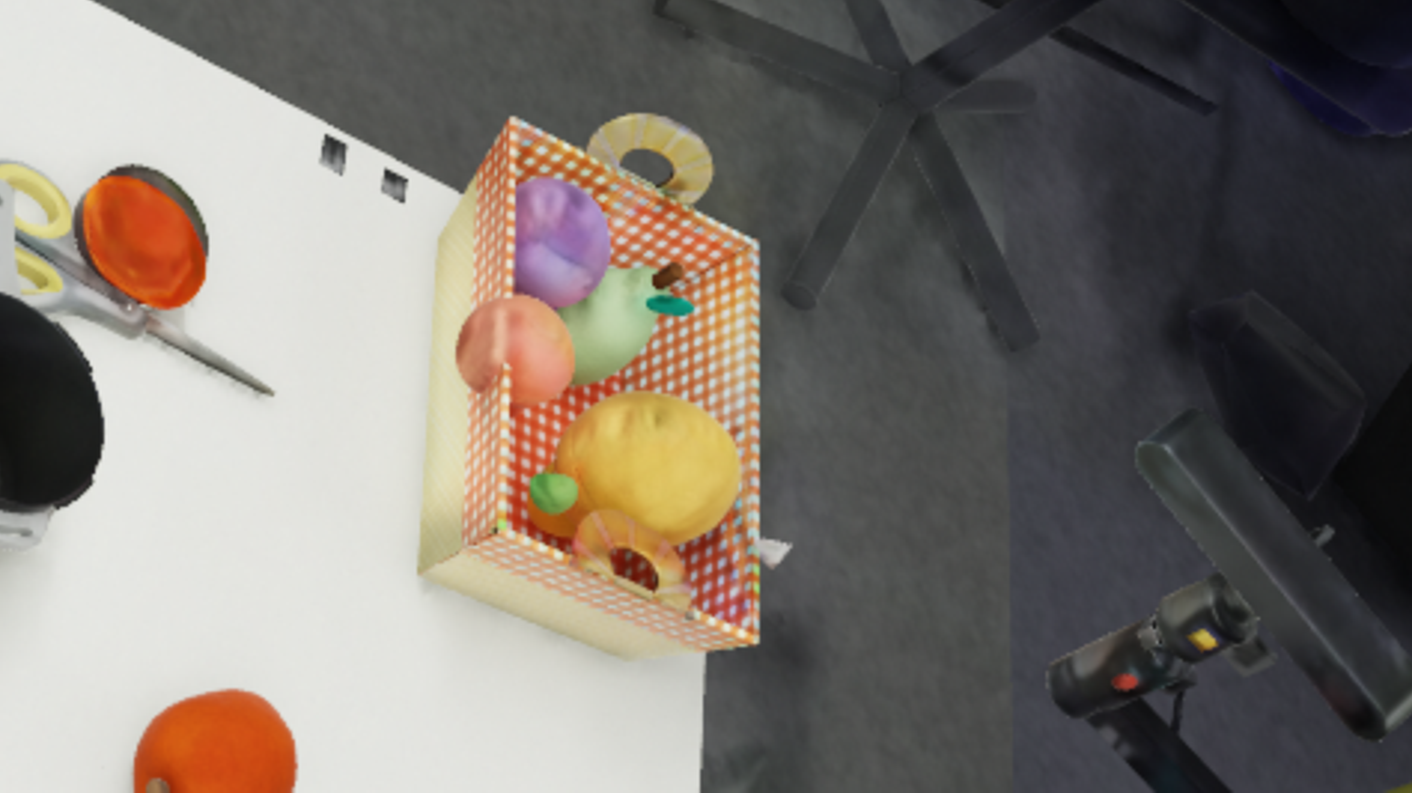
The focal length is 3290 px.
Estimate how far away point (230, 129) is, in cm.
182.8
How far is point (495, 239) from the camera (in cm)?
179.5
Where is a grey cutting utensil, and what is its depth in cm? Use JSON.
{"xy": [75, 296], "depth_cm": 168.8}
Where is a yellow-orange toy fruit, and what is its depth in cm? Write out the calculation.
Position in the image: (644, 454)
Edges: (554, 459), (741, 474)
Apparent size = √((741 − 554)² + (474 − 459)²) = 188 px
Actual size ≈ 10.2 cm
Depth = focal length × actual size ÷ apparent size = 3290 × 10.2 ÷ 188 = 178.5 cm
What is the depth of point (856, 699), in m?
3.118
